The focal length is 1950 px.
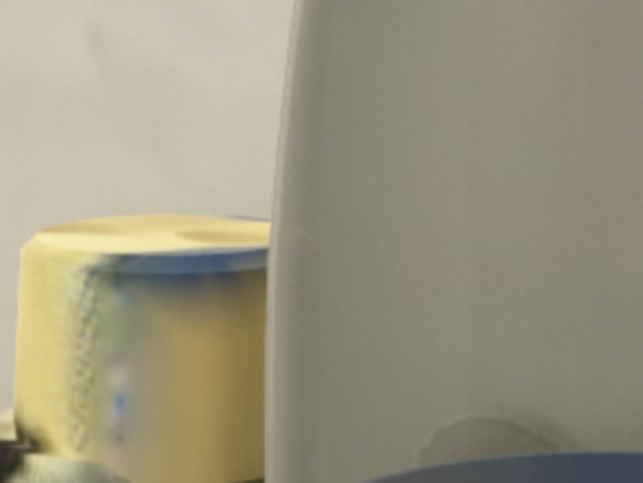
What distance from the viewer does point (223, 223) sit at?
0.274 meters

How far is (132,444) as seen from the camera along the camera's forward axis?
0.247m

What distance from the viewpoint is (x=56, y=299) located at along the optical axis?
0.819ft

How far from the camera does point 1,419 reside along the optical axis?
0.272 meters

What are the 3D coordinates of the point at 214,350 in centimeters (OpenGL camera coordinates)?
(-1.4, -1.4, -24.7)

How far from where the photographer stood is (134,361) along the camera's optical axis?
246 millimetres

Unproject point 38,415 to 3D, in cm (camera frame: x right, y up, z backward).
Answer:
(-3.7, -2.2, -25.4)

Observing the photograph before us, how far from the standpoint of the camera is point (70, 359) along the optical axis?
0.817 ft

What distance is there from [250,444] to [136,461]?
1.5 centimetres

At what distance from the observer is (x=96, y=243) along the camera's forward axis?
0.255 metres

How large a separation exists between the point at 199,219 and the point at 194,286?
3.4 centimetres

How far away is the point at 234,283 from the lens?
0.247 metres

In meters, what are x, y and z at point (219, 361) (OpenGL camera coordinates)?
(-0.013, -0.015, -0.248)

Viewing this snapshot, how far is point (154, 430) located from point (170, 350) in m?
0.010

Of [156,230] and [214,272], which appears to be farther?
[156,230]

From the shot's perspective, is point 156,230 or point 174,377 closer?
point 174,377

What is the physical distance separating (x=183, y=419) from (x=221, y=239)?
0.026 m

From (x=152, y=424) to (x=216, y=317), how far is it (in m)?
0.016

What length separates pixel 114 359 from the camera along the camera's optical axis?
9.70 inches

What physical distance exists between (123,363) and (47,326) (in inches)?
0.49
